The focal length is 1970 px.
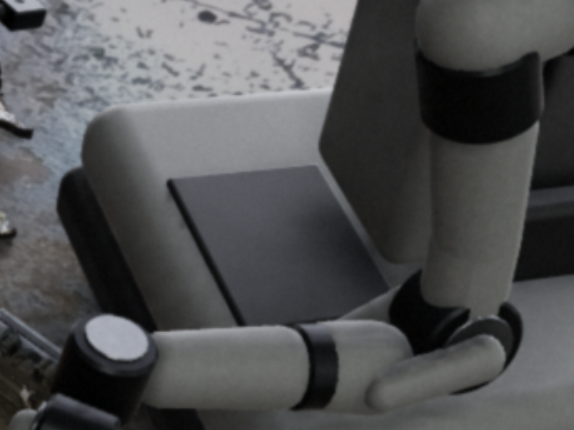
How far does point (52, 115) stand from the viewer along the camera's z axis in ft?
6.93

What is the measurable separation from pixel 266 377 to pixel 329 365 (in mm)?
52

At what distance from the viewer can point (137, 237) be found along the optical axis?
5.671ft

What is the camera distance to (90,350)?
1.35 metres

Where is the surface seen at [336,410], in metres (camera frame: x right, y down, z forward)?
(0.036, 0.145, 1.458)

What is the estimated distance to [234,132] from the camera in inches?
71.98

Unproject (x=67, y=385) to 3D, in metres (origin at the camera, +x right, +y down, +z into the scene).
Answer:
(-0.150, 0.117, 1.358)

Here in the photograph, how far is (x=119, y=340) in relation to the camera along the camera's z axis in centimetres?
135.9

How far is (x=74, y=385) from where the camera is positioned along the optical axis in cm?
135.4

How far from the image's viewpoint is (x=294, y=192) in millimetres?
1768

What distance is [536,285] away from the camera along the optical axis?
5.738ft

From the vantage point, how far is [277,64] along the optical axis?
2269mm

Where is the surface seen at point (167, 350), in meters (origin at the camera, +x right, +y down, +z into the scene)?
(-0.083, 0.095, 1.379)
